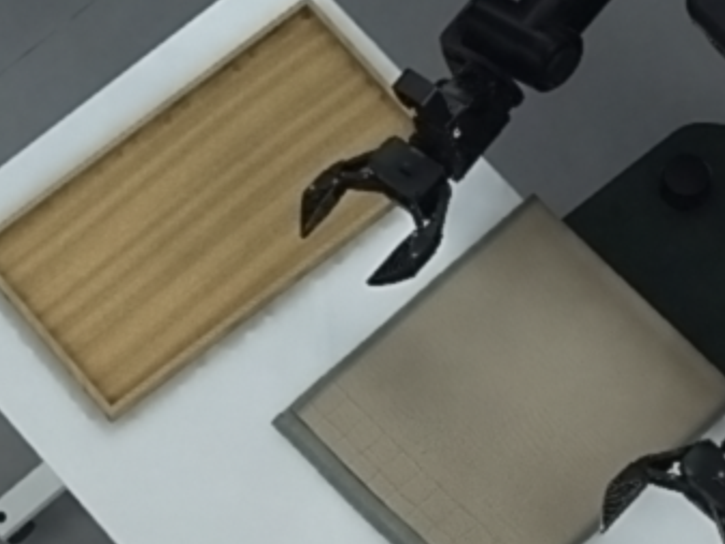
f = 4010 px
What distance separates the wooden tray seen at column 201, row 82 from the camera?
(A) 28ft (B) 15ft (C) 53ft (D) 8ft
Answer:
B
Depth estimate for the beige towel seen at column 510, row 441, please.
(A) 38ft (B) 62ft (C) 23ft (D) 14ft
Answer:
D
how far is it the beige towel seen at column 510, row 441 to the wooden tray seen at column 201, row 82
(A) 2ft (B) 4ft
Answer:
A
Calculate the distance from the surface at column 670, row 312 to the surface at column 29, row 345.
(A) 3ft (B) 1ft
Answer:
A
